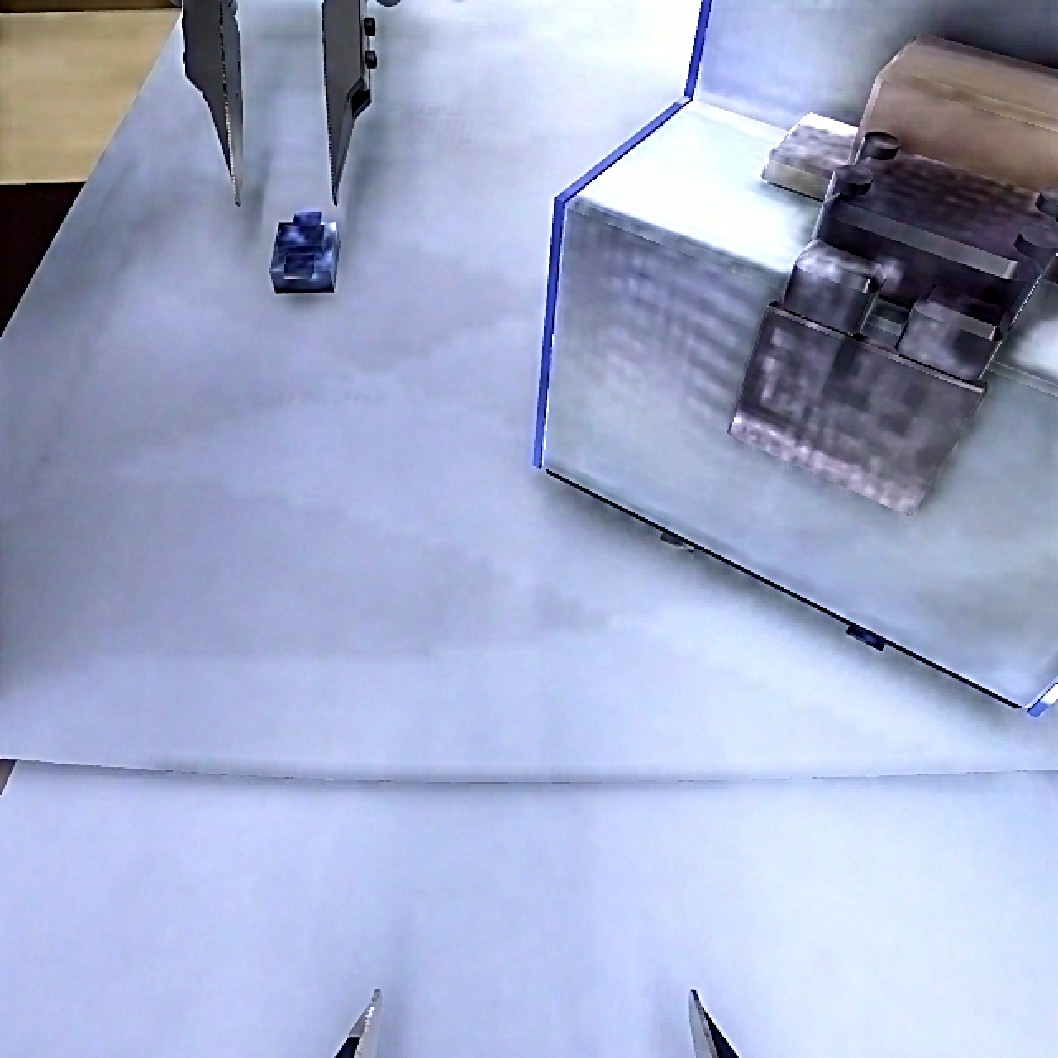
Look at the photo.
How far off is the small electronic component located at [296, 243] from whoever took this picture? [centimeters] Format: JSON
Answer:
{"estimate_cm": 27.8}
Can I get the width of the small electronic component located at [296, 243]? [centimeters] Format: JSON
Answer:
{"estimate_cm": 2.1}
